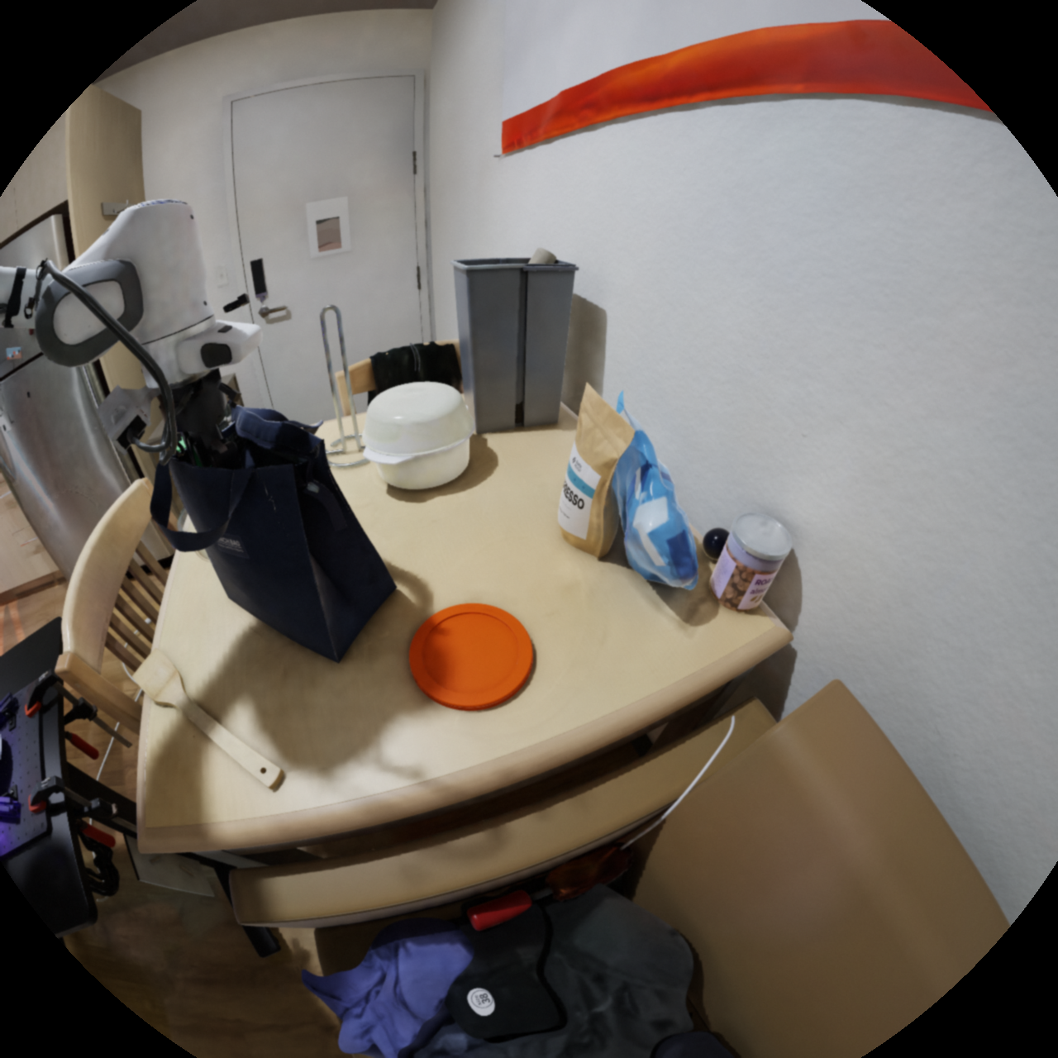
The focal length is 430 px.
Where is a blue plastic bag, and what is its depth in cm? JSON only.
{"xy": [643, 495], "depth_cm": 48.3}
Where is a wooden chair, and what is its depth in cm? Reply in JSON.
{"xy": [98, 588], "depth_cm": 43.3}
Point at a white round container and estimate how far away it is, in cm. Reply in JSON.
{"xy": [426, 407], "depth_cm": 67.3}
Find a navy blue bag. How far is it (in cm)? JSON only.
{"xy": [293, 515], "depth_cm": 36.7}
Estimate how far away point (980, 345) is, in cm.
21.3
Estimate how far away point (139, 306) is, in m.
0.22
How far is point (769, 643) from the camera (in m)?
0.51
